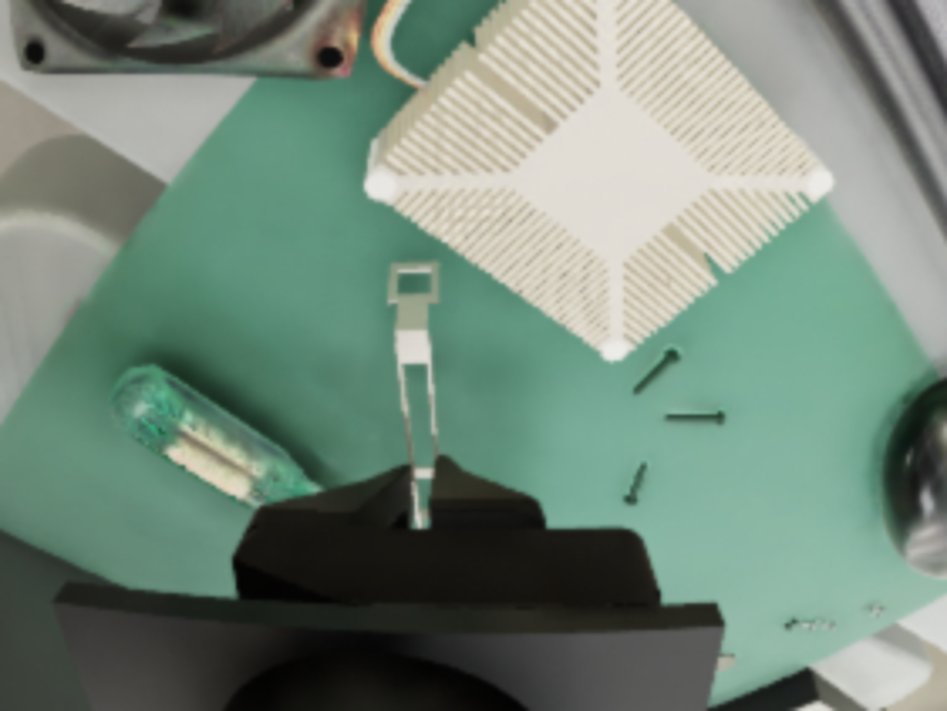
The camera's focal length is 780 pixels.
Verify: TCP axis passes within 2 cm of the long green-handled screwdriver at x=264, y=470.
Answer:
No.
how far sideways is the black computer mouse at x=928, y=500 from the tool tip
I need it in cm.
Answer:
17.6 right
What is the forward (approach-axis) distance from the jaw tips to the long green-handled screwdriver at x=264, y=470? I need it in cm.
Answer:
1.2
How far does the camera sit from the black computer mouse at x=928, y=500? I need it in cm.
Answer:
24.6
